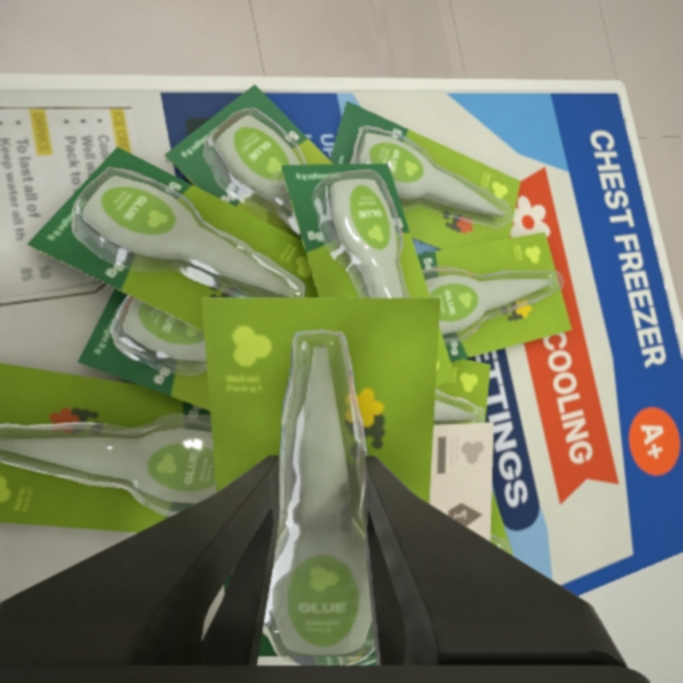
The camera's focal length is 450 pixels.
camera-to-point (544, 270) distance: 264 millimeters
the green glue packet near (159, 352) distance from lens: 184 millimeters
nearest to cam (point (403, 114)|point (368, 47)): point (403, 114)
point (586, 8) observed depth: 1497 millimeters
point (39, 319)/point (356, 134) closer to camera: point (39, 319)
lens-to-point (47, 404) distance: 183 millimeters
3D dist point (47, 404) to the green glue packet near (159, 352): 50 millimeters
